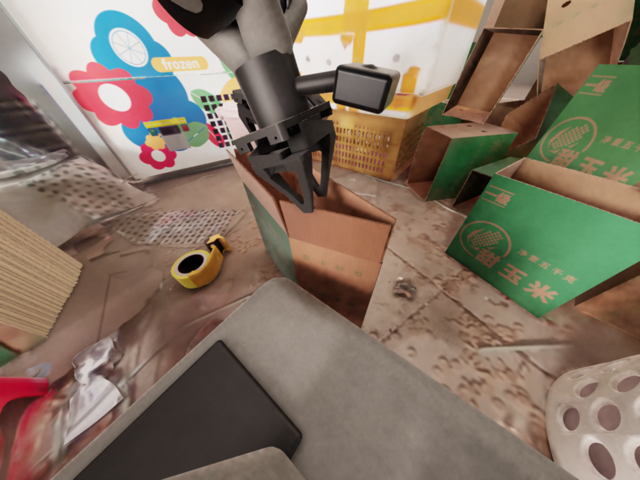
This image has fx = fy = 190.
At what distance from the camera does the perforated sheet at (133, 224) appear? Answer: 728 mm.
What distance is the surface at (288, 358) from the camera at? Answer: 234 mm.
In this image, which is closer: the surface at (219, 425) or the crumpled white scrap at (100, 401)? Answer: The surface at (219, 425).
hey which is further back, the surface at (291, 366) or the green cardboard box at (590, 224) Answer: The green cardboard box at (590, 224).
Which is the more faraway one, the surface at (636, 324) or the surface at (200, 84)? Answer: The surface at (200, 84).
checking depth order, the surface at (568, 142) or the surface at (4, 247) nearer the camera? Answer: The surface at (4, 247).
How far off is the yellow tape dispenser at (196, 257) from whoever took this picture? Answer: 580 mm.
